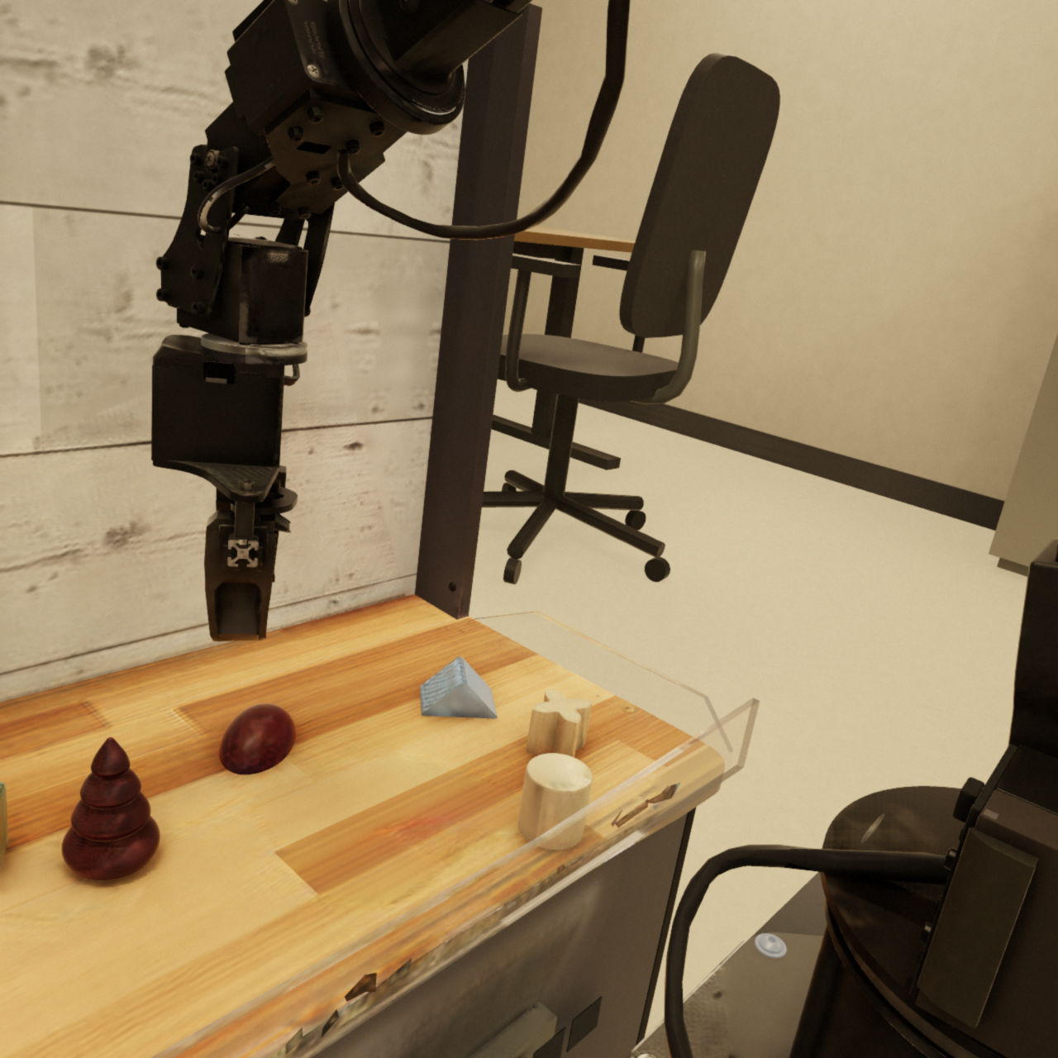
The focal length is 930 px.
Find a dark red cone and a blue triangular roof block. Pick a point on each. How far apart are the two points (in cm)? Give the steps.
Dark red cone: at (116, 807), depth ≈ 34.0 cm
Blue triangular roof block: at (443, 693), depth ≈ 48.4 cm
Offset across the image ≈ 10.7 cm
Depth offset = 48.4 − 34.0 = 14.4 cm
Straight-line distance = √(offset across the image² + depth offset²) = √(10.7² + 14.4²) = 17.9 cm
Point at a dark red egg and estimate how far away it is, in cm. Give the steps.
Position in the image: (259, 741)
Edges: (227, 770), (286, 711)
Apparent span = √((286 − 227)² + (770 − 711)²) = 83 px
Physical span ≈ 4.0 cm
Depth = focal length × physical span ÷ apparent span = 930 × 4.0 ÷ 83 = 44.8 cm
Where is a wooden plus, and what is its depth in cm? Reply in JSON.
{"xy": [551, 731], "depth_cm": 46.0}
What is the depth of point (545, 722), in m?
0.457
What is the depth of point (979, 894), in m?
0.174
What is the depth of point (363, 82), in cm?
27.4
